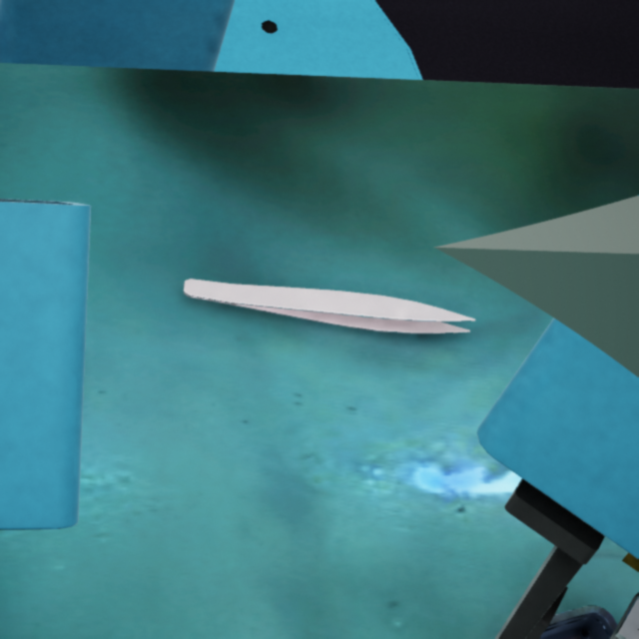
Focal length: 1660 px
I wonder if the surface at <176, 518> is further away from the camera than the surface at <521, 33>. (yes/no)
no
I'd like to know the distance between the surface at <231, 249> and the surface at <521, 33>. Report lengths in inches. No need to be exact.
approx. 48 inches
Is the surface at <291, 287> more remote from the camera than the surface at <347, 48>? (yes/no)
no
